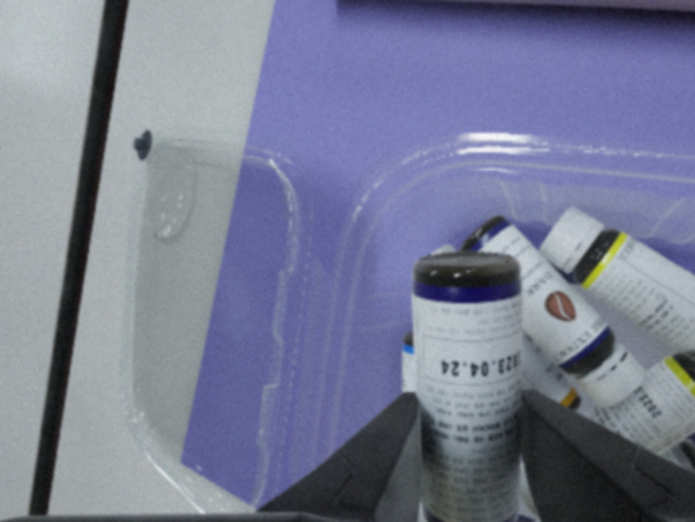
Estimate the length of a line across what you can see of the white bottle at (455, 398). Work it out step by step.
Physical size ≈ 2.2 cm
Endpoints: (419, 398), (521, 398)
Apparent size = 521 − 419 = 102 px
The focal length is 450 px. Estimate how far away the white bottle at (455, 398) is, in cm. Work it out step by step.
Depth = focal length × physical size / apparent size = 450 × 2.2 / 102 = 9.7 cm
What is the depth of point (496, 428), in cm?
9.2
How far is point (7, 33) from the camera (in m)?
0.29
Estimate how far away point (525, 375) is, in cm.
16.2
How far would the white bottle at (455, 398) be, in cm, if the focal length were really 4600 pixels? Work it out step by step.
Depth = focal length × physical size / apparent size = 4600 × 2.2 / 102 = 99.2 cm
